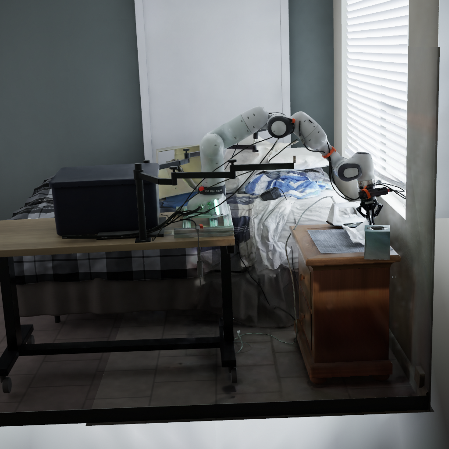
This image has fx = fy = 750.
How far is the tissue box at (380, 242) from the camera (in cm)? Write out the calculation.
True size ≈ 10.8 cm
Edge pixels: (364, 242), (390, 242)
Size in pixels = 390 − 364 = 26 px
Distance from the camera = focal length × true size ÷ size in pixels = 750 × 10.8 ÷ 26 = 311.5 cm
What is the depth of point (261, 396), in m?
3.406
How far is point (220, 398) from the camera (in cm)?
340.1
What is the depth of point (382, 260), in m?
3.324
